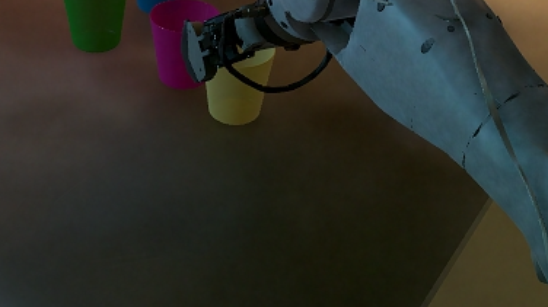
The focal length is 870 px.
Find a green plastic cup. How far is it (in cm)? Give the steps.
Position in the image: (107, 6)
Edges: (65, 9), (124, 9)
Size in pixels = 124 - 65 = 59 px
True size ≈ 6.7 cm
Depth = focal length × true size / size in pixels = 870 × 6.7 / 59 = 98.8 cm
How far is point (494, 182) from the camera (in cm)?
56.5
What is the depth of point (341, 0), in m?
0.67
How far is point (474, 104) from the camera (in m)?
0.57
